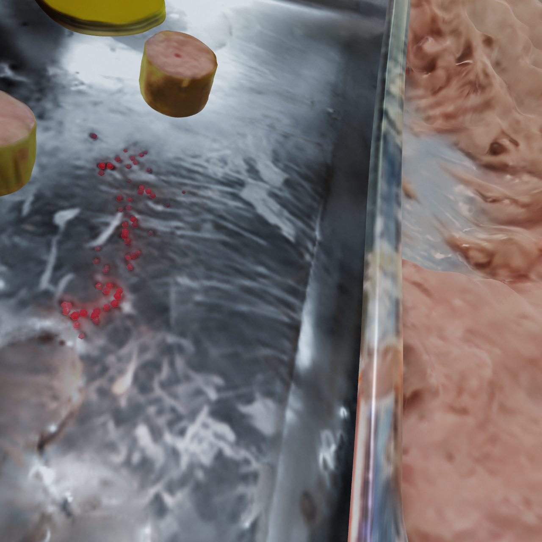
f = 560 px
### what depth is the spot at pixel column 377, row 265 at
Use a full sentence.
The spot at pixel column 377, row 265 lies at roughly 18.4 cm from the camera.

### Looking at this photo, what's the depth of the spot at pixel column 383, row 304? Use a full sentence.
The spot at pixel column 383, row 304 sits 17.4 cm from the camera.

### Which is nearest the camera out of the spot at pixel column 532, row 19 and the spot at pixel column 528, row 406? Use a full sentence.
Of the two, the spot at pixel column 532, row 19 and the spot at pixel column 528, row 406, the one nearest the camera is the spot at pixel column 528, row 406.

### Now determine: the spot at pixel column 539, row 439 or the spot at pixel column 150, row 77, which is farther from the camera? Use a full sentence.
For the spot at pixel column 539, row 439 versus the spot at pixel column 150, row 77, the deeper object is the spot at pixel column 150, row 77.

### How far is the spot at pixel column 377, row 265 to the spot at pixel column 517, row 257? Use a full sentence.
The real-world distance between the spot at pixel column 377, row 265 and the spot at pixel column 517, row 257 is approximately 14.1 cm.

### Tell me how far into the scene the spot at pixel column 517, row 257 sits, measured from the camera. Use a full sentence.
Relative to the camera, the spot at pixel column 517, row 257 sits at a depth of 29.0 cm.

